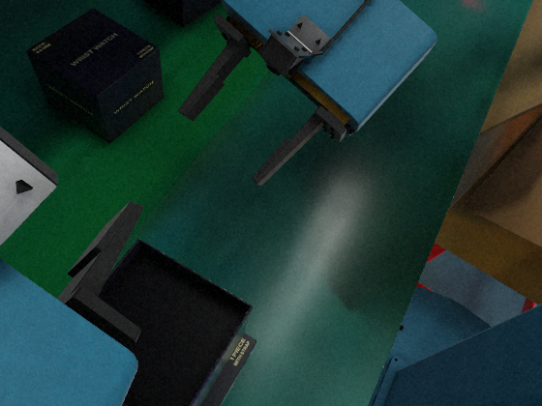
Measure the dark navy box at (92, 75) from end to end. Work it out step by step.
Physical size ~ 12.4 cm
Edge pixels: (55, 108), (139, 35)
Apparent size = sqrt((139 - 55)**2 + (108 - 35)**2) = 111 px
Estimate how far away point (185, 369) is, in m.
0.27
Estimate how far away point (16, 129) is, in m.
0.48
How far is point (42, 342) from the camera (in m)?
0.12
